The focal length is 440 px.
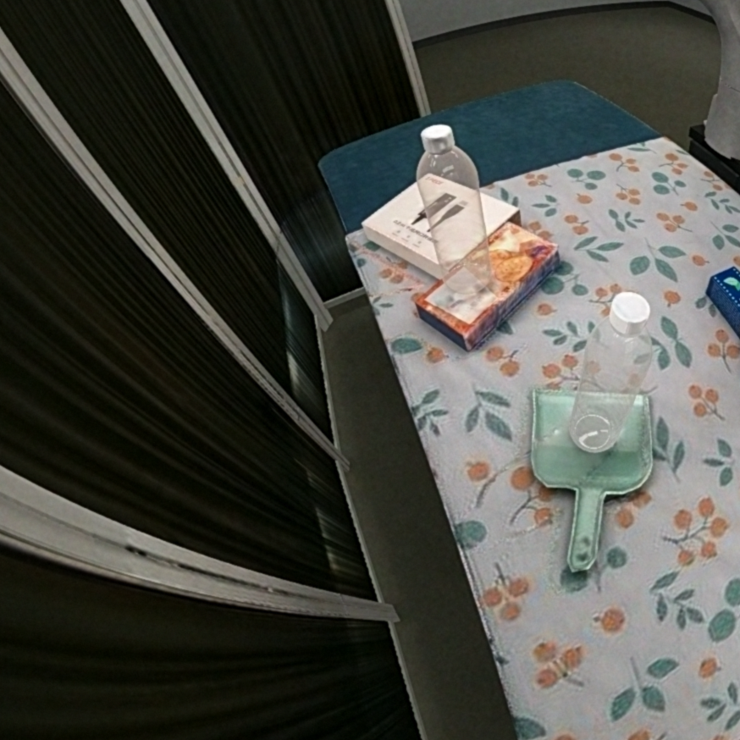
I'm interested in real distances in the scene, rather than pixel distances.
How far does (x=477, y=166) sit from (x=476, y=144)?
0.087 meters

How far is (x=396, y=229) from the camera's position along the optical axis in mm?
660

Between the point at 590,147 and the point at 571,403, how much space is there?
562 mm

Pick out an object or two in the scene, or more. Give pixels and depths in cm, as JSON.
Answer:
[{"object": "clear bottle", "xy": [599, 395], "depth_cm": 33.4}]

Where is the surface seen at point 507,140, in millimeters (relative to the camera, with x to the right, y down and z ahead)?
(281, -465, 779)

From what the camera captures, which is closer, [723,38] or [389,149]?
[723,38]

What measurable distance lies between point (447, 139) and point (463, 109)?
663 millimetres

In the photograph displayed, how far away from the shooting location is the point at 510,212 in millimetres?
610

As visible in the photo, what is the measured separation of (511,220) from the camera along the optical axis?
612 millimetres

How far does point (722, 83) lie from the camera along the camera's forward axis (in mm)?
494

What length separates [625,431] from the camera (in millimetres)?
430

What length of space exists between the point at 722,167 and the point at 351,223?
75.0 cm

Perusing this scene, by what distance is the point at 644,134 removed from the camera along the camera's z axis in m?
0.690

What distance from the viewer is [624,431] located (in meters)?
0.430

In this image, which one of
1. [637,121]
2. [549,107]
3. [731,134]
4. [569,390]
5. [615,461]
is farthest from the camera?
[549,107]

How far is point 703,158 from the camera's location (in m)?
0.639

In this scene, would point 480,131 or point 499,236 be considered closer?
point 499,236

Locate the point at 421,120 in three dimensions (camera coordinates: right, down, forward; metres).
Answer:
(0.123, -0.586, 0.915)
